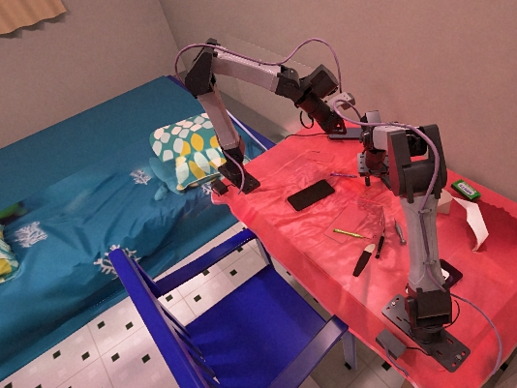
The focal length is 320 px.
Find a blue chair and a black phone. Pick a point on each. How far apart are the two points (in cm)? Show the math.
Blue chair: pixel (270, 351), depth ≈ 106.3 cm
Black phone: pixel (307, 200), depth ≈ 111.2 cm
Difference in the image plane ≈ 51.7 cm
Depth difference = 111.2 - 106.3 = 4.9 cm
Total distance = √(difference in the image plane² + depth difference²) = √(51.7² + 4.9²) = 51.9 cm
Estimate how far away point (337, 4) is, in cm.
111.9
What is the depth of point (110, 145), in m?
1.985
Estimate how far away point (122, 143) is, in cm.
198.2
